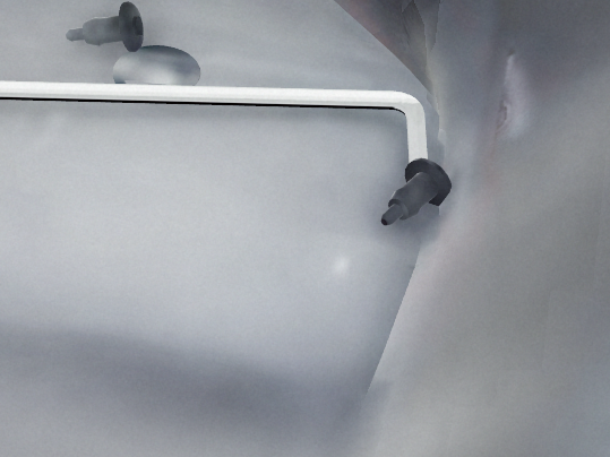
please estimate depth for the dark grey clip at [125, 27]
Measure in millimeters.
381
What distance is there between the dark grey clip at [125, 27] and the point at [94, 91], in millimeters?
18
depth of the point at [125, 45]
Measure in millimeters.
383
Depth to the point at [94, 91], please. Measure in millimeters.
373
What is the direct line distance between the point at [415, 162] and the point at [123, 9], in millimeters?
79
